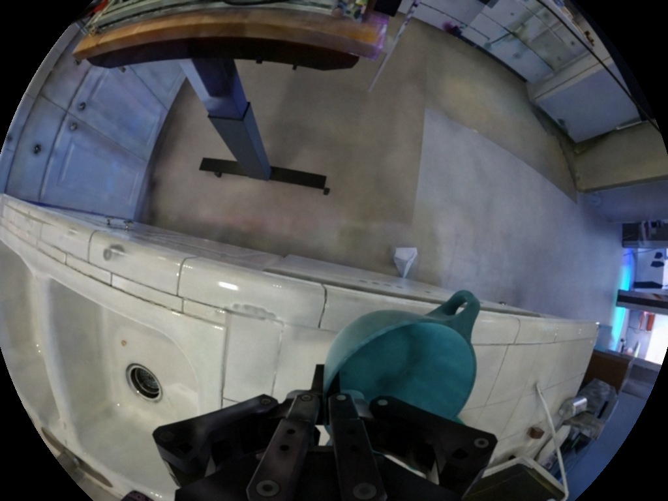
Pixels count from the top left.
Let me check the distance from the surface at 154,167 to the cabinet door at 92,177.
49.2 centimetres
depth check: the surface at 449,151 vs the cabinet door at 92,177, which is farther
the surface at 449,151
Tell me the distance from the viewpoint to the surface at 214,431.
6.5 centimetres
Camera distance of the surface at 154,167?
101.1 centimetres
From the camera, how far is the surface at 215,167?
100.9 centimetres
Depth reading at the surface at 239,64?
106.8 centimetres
